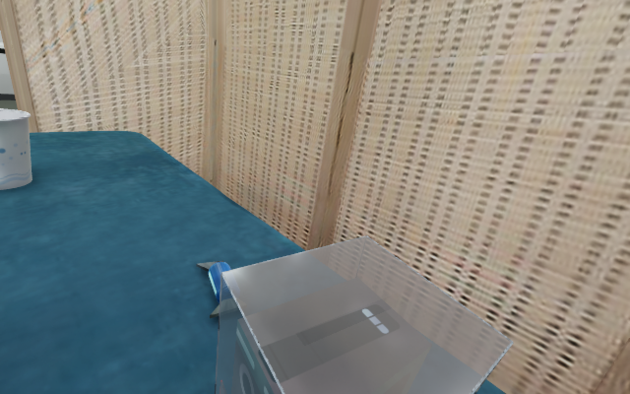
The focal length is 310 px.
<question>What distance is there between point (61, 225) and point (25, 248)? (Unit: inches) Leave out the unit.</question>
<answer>1.9</answer>
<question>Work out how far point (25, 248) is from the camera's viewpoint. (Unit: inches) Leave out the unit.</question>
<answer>12.0</answer>
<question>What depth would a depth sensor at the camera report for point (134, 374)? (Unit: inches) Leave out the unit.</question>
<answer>7.9</answer>
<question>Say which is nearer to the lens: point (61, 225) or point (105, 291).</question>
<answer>point (105, 291)</answer>
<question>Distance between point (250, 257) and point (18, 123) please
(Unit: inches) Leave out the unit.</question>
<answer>13.7</answer>
